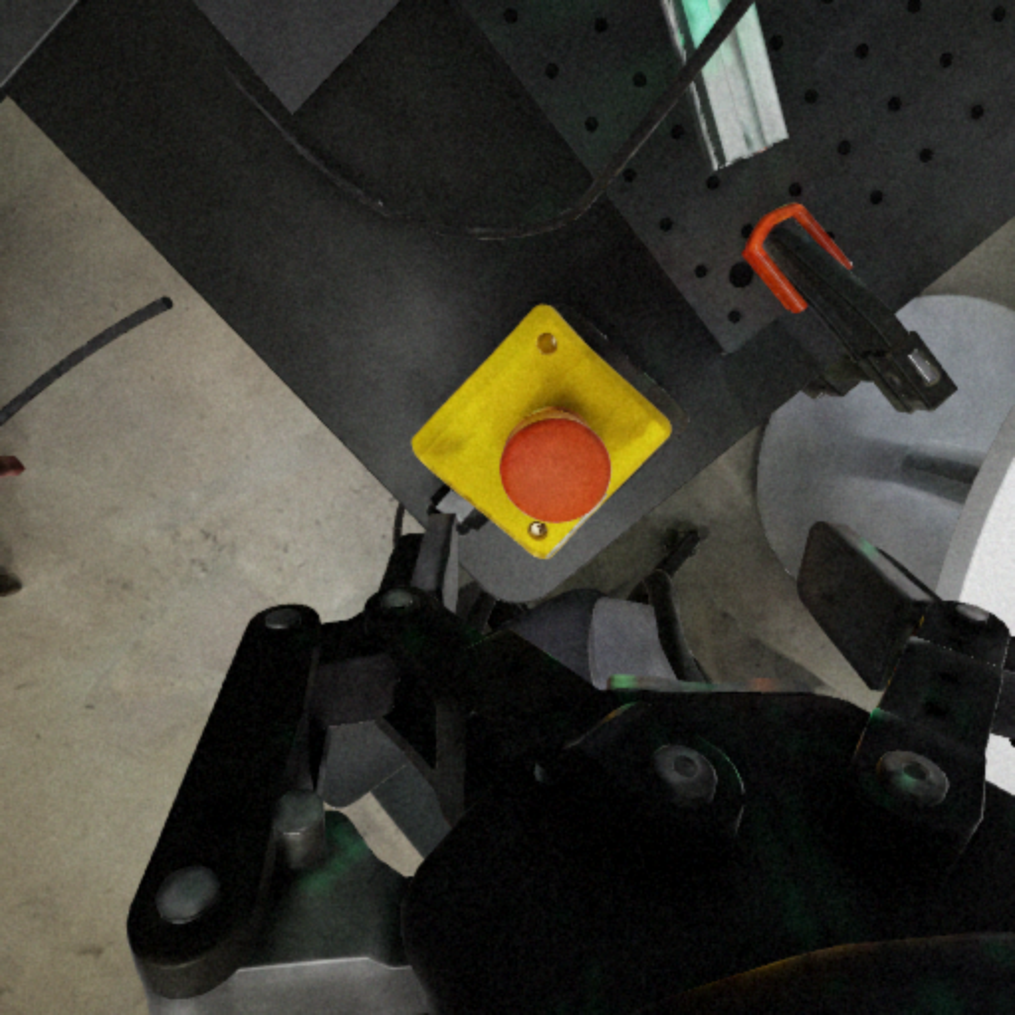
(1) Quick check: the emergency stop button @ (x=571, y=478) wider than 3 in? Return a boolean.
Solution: false
